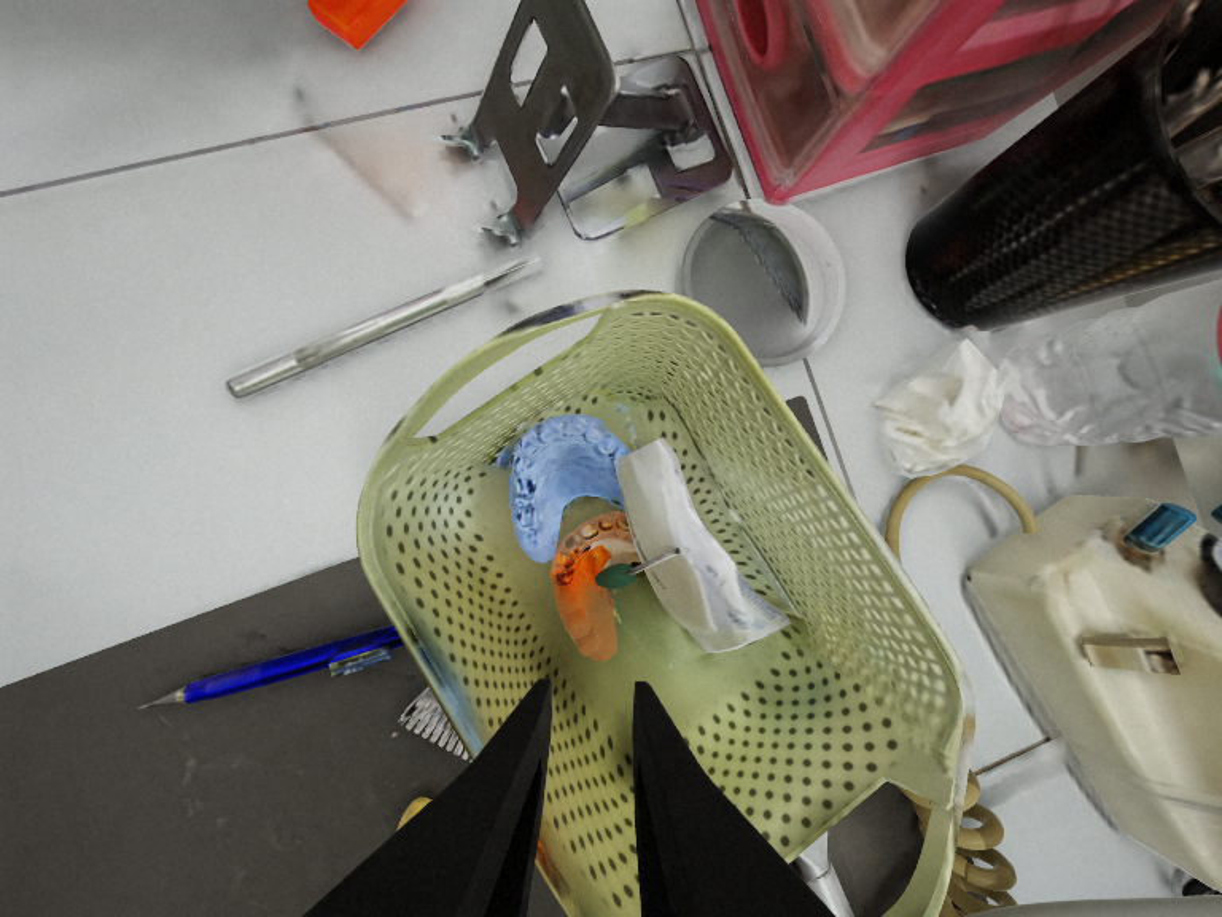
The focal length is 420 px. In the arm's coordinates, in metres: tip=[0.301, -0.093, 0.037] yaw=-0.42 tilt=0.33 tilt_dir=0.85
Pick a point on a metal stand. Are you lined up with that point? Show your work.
Metal stand: at (556, 104)
Spot straight below the gripper: (579, 601)
Offset right in the image ~ -0.016 m
Offset up in the image ~ 0.197 m
Image right, in the arm's axes = (cos(yaw), sin(yaw)) = (cos(-0.42), sin(-0.42)) = (0.913, -0.408)
Image up, in the arm's axes = (-sin(yaw), cos(yaw)) = (0.408, 0.913)
Move = offset right * image right + offset up * image up = -0.016 * (0.913, -0.408) + 0.197 * (0.408, 0.913) = (0.066, 0.186) m
New position = tip + move = (0.301, -0.093) + (0.066, 0.186) = (0.367, 0.093) m
Distance to move = sqrt(0.066**2 + 0.186**2) = 0.197 m
Lined up (within 0.02 m)? 0.197 >= 0.02, so no
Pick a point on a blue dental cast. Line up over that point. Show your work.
Blue dental cast: at (564, 441)
Spot straight below the gripper: (579, 601)
Offset right in the image ~ -0.008 m
Offset up in the image ~ 0.067 m
Image right, in the arm's axes = (cos(yaw), sin(yaw)) = (cos(-0.42), sin(-0.42)) = (0.913, -0.408)
Image up, in the arm's axes = (-sin(yaw), cos(yaw)) = (0.408, 0.913)
Move = offset right * image right + offset up * image up = -0.008 * (0.913, -0.408) + 0.067 * (0.408, 0.913) = (0.020, 0.064) m
New position = tip + move = (0.301, -0.093) + (0.020, 0.064) = (0.321, -0.029) m
Distance to move = sqrt(0.020**2 + 0.064**2) = 0.067 m
Lined up already (within 0.02 m)? 0.067 >= 0.02, so no
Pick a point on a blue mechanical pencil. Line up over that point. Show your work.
Blue mechanical pencil: at (221, 685)
Spot straight below the gripper: (579, 601)
Offset right in the image ~ -0.141 m
Offset up in the image ~ -0.035 m
Image right, in the arm's axes = (cos(yaw), sin(yaw)) = (cos(-0.42), sin(-0.42)) = (0.913, -0.408)
Image up, in the arm's axes = (-sin(yaw), cos(yaw)) = (0.408, 0.913)
Move = offset right * image right + offset up * image up = -0.141 * (0.913, -0.408) + (-0.035) * (0.408, 0.913) = (-0.143, 0.026) m
New position = tip + move = (0.301, -0.093) + (-0.143, 0.026) = (0.158, -0.067) m
Distance to move = sqrt((-0.143)**2 + 0.026**2) = 0.145 m
Lined up already (within 0.02 m)? 0.145 >= 0.02, so no
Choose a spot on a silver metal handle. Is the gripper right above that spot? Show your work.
Silver metal handle: at (457, 296)
Spot straight below the gripper: (579, 601)
Offset right in the image ~ -0.058 m
Offset up in the image ~ 0.132 m
Image right, in the arm's axes = (cos(yaw), sin(yaw)) = (cos(-0.42), sin(-0.42)) = (0.913, -0.408)
Image up, in the arm's axes = (-sin(yaw), cos(yaw)) = (0.408, 0.913)
Move = offset right * image right + offset up * image up = -0.058 * (0.913, -0.408) + 0.132 * (0.408, 0.913) = (0.001, 0.144) m
New position = tip + move = (0.301, -0.093) + (0.001, 0.144) = (0.302, 0.051) m
Distance to move = sqrt(0.001**2 + 0.144**2) = 0.144 m
Lined up (within 0.02 m)? 0.144 >= 0.02, so no
